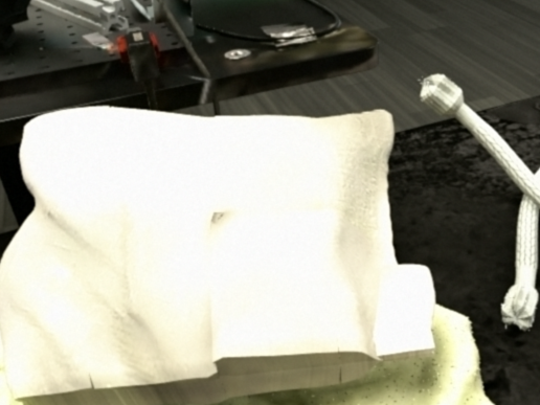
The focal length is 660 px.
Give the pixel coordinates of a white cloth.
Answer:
(108, 277)

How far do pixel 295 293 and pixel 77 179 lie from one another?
113 mm

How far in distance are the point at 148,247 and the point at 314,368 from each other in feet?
0.285

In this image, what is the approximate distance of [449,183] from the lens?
48.0cm

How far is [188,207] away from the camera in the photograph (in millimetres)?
296

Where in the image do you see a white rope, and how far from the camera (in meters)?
[516,309], 0.338 meters

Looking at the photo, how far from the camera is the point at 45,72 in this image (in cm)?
52.9

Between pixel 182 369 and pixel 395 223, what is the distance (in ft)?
0.724

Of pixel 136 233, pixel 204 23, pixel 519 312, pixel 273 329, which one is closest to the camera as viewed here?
pixel 273 329

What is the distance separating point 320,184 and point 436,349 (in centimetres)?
9.6

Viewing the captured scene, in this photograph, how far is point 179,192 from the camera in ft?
0.989

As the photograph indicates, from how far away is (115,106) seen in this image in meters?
0.512

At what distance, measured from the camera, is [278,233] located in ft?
0.958

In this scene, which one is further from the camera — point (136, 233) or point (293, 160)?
point (293, 160)

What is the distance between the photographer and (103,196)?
11.75 inches

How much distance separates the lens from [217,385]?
0.924 feet

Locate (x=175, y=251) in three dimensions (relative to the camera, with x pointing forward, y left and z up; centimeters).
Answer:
(28.4, 4.0, -2.1)

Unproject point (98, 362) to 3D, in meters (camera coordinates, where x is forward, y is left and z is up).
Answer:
(0.271, 0.069, -0.065)

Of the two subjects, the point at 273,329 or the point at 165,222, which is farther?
the point at 165,222
